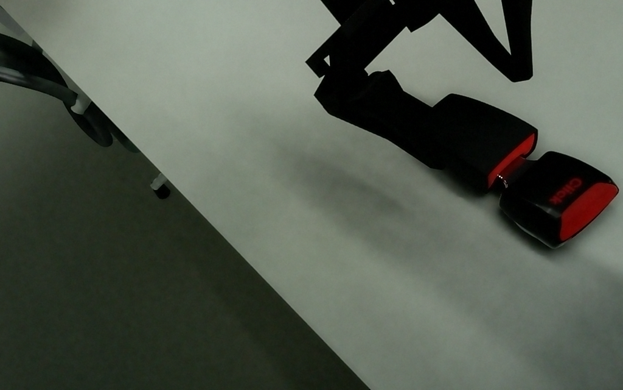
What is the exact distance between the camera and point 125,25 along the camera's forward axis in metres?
0.592

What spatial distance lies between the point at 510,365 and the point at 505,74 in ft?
0.598

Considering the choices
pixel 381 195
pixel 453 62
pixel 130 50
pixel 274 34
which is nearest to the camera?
pixel 381 195

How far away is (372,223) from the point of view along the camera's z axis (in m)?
0.277

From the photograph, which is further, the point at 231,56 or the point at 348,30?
the point at 231,56

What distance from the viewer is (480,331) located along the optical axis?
0.220 meters

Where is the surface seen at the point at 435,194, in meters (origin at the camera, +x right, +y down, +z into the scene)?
(0.097, -0.001, 0.267)

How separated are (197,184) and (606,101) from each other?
0.363 metres

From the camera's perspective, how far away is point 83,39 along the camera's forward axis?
0.633 metres

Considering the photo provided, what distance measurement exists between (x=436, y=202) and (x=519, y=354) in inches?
4.40

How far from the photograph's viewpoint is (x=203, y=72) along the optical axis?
450 millimetres

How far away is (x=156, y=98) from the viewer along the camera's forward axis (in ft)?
1.531

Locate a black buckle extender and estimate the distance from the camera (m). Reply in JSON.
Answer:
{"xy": [567, 200], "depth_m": 0.204}

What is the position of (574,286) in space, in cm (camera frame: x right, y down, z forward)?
(16.3, 5.7, 21.1)

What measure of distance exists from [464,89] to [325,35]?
0.176 metres

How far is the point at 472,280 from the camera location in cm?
23.4

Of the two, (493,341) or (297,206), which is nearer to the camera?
(493,341)

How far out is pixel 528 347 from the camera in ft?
0.682
